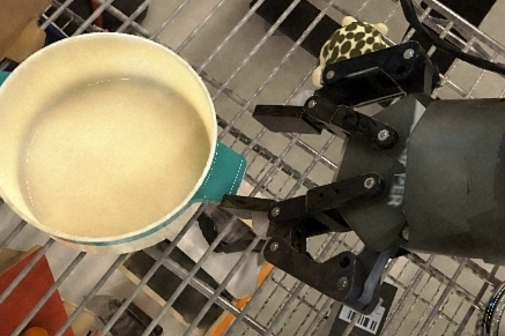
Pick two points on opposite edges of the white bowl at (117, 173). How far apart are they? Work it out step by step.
Physical size ≈ 13.1 cm
Opposite edges: (69, 37), (146, 246)
Size in pixels = √((146 − 69)² + (246 − 37)²) = 223 px
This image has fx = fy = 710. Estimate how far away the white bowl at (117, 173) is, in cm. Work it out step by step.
Depth = focal length × physical size / size in pixels = 710 × 13.1 / 223 = 41.7 cm
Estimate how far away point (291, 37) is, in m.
1.22
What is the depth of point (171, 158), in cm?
45.6
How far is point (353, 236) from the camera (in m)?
1.20
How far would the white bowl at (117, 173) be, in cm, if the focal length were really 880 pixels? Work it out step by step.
Depth = focal length × physical size / size in pixels = 880 × 13.1 / 223 = 51.7 cm
